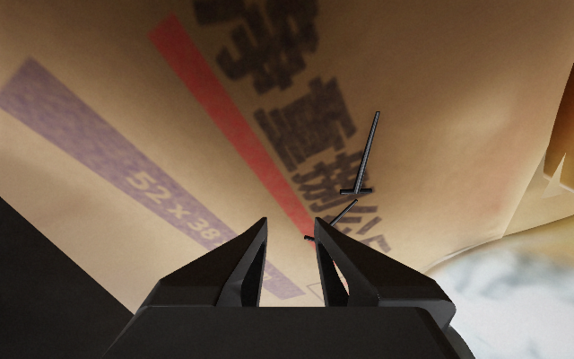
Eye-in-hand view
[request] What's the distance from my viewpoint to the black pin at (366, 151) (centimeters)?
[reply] From where the picture was taken, the black pin at (366, 151) is about 13.6 centimeters away.
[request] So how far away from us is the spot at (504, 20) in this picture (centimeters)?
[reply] The spot at (504, 20) is at a depth of 9.5 centimeters.
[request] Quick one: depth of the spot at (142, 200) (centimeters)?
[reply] The spot at (142, 200) is at a depth of 16.6 centimeters.
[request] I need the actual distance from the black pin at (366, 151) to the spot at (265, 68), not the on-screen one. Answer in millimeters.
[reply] The distance separating the black pin at (366, 151) and the spot at (265, 68) is roughly 91 millimeters.
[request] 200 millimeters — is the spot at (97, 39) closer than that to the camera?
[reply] Yes
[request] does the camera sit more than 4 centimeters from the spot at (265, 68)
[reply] Yes
